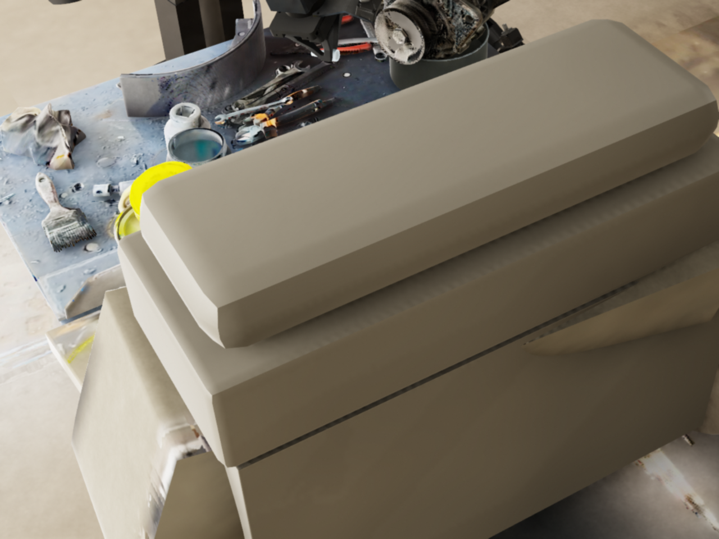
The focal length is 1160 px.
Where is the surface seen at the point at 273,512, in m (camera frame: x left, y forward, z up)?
(0.066, 0.890, -0.186)

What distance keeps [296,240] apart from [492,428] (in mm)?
287

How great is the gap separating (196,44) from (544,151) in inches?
59.03

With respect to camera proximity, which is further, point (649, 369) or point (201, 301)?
point (649, 369)

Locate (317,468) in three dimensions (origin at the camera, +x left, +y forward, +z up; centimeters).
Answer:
(3.2, 88.3, -15.1)

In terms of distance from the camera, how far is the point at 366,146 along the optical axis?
85.4 cm

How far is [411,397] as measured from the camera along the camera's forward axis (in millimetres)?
886

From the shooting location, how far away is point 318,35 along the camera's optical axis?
1459mm

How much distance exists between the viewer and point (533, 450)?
1.03 meters

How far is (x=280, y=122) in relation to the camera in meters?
1.65

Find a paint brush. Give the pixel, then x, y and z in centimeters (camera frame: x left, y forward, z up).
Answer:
(73, 221), at (37.1, 151.3, 6.2)

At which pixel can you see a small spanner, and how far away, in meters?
(278, 104), 1.666 meters

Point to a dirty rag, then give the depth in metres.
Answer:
(59, 138), 1.606 metres

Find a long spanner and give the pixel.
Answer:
[324,67]

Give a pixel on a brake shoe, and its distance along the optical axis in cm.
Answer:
(221,79), 168.3 cm

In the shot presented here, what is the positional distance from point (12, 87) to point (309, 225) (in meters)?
2.44

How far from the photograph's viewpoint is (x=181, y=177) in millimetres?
843

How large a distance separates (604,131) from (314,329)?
10.26 inches

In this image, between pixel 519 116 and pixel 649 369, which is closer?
pixel 519 116

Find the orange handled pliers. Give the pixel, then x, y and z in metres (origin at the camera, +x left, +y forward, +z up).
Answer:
(304, 111), at (0.078, 1.659, 0.225)

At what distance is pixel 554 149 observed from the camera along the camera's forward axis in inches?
33.25

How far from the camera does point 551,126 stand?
0.86 m

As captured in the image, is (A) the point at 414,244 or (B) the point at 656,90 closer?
(A) the point at 414,244
